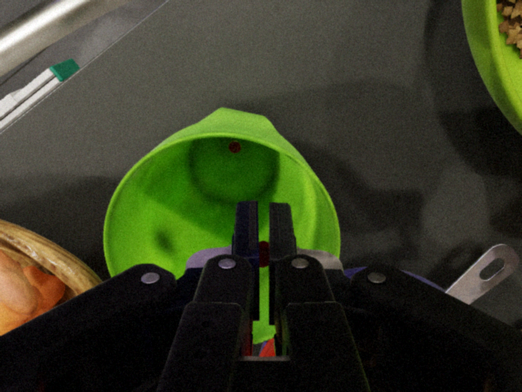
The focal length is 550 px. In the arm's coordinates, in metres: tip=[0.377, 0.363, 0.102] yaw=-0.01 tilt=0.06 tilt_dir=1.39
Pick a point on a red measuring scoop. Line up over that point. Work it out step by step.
Red measuring scoop: at (468, 283)
Going straight down, the gripper lands at: (259, 135)
Gap right in the picture ≈ 0.102 m
Gap up in the picture ≈ -0.062 m
Picture right, in the arm's axes = (cos(yaw), sin(yaw)) = (cos(-0.01), sin(-0.01)) = (1.000, -0.010)
Picture up, in the arm's axes = (-sin(yaw), cos(yaw)) = (0.010, 1.000)
Move = gap right * picture right + gap up * picture up = 0.102 * (1.000, -0.010) + (-0.062) * (0.010, 1.000) = (0.101, -0.063) m
Goal = tip + move = (0.377, 0.363) + (0.101, -0.063) = (0.478, 0.300) m
Distance to move = sqrt(0.101^2 + (-0.063)^2) = 0.119 m
Lined up before moving (within 0.02 m)? 0.119 >= 0.02, so no
